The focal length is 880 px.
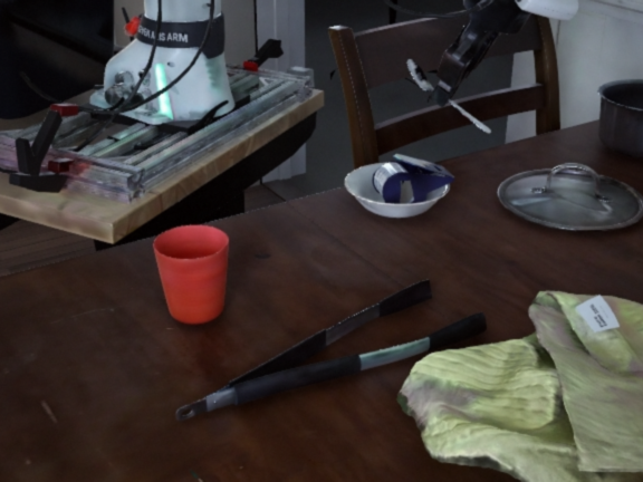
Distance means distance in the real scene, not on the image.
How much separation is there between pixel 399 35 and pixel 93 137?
466 millimetres

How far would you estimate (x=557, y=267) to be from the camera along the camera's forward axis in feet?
3.347

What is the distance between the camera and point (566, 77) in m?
1.729

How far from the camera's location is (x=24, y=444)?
0.750 metres

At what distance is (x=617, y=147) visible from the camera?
1.309 meters

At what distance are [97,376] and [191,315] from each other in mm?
115

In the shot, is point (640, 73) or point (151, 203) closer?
point (151, 203)

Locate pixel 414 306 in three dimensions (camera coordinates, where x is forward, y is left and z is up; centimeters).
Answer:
(94.5, -10.0, -7.0)

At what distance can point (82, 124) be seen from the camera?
1.324m

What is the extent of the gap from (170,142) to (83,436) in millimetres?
564

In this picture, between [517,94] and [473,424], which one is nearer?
[473,424]

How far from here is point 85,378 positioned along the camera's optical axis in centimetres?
83.2

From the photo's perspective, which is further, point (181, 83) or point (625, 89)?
point (625, 89)

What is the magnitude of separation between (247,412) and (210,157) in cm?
57.4

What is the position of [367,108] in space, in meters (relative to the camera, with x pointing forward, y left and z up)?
(1.241, -0.065, 0.186)

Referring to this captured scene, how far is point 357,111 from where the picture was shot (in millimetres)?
1234

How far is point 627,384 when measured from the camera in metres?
0.747
